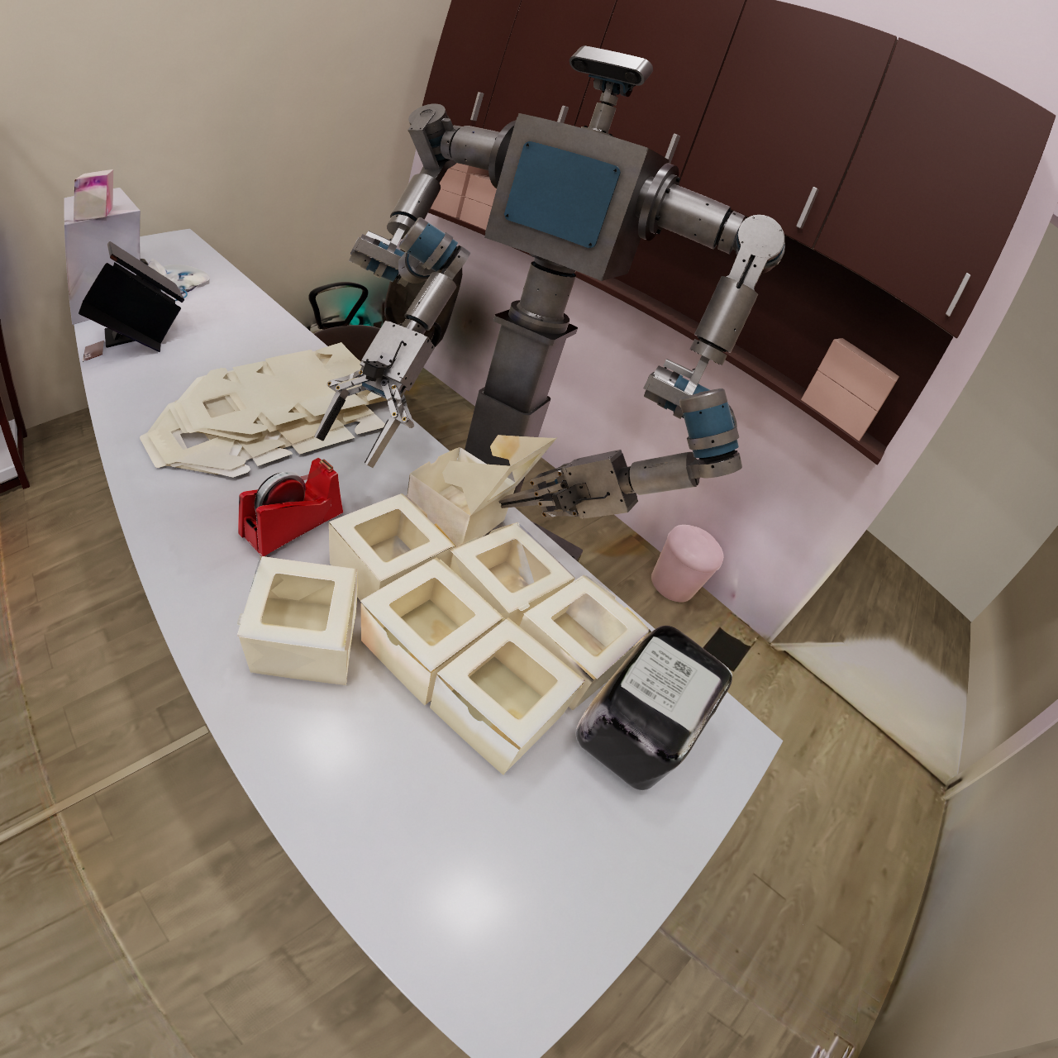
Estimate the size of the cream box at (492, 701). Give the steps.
Real span ≈ 15.3 cm
Opposite edges: (460, 736), (543, 647)
Span in the image = √((543 - 460)² + (736 - 647)²) = 122 px
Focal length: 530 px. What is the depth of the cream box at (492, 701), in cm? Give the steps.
Depth = focal length × real span / span in the image = 530 × 15.3 / 122 = 66.5 cm
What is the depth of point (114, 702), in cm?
118.6
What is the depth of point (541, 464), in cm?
266.8
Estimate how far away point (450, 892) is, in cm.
47.6
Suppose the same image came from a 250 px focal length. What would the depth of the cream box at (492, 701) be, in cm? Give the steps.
Depth = focal length × real span / span in the image = 250 × 15.3 / 122 = 31.4 cm
